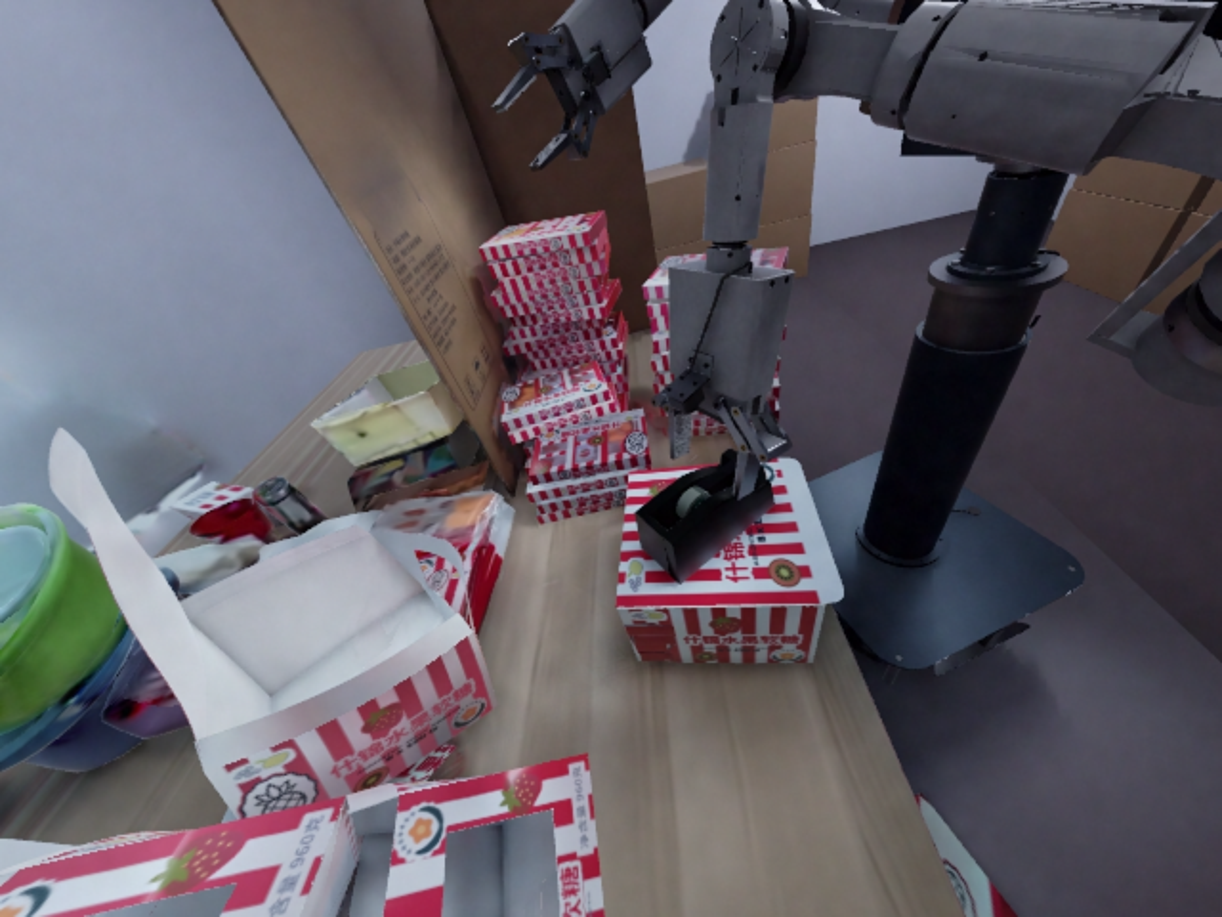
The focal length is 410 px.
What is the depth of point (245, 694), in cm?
44.8
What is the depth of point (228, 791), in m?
0.307
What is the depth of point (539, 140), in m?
0.924
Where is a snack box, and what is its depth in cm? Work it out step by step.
Pixel: (537, 234)
Endpoints: (479, 247), (605, 226)
Apparent span = sqrt((605 - 479)^2 + (247 - 226)^2) = 128 px
Physical span ≈ 22.9 cm
Distance from the camera = focal length * physical span / apparent span = 410 * 22.9 / 128 = 73.4 cm
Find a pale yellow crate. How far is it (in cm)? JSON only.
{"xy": [384, 411], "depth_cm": 66.6}
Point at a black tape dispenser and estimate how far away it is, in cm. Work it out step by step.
Pixel: (715, 520)
Endpoints: (678, 478), (730, 542)
Apparent span = sqrt((730 - 678)^2 + (542 - 478)^2) = 82 px
Physical span ≈ 9.2 cm
Distance from the camera = focal length * physical span / apparent span = 410 * 9.2 / 82 = 46.0 cm
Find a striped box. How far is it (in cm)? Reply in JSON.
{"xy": [277, 656], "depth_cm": 49.8}
